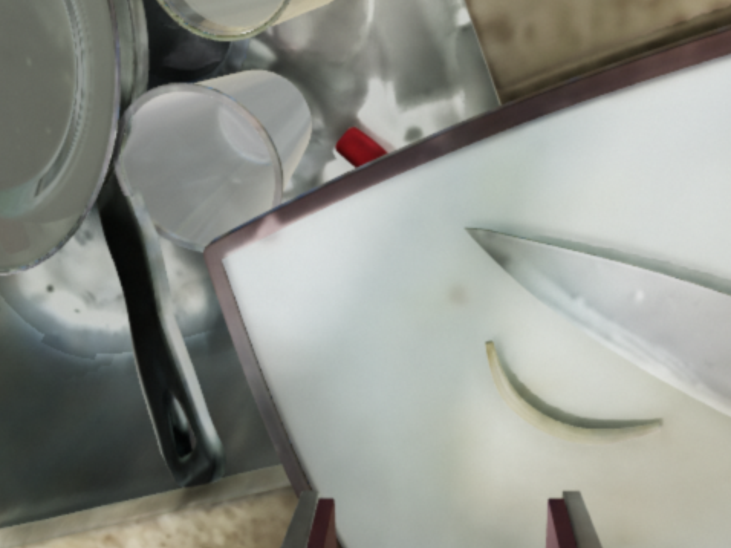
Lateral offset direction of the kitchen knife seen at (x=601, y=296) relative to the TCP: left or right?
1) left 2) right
2
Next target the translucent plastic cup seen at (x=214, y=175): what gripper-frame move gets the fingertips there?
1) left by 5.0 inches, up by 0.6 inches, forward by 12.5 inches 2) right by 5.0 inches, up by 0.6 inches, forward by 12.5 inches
1
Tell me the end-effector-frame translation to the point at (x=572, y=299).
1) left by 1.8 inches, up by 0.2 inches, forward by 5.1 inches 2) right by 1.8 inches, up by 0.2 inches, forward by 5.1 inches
2
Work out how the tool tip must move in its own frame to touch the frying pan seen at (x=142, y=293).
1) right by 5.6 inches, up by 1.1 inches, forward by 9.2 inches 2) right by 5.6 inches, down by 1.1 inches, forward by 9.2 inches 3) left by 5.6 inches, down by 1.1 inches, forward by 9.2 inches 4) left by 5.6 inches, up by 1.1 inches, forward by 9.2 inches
3
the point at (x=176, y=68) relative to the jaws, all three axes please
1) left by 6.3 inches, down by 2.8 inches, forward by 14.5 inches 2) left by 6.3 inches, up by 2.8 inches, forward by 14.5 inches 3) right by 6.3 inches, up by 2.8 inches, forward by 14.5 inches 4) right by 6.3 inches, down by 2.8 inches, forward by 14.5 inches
2
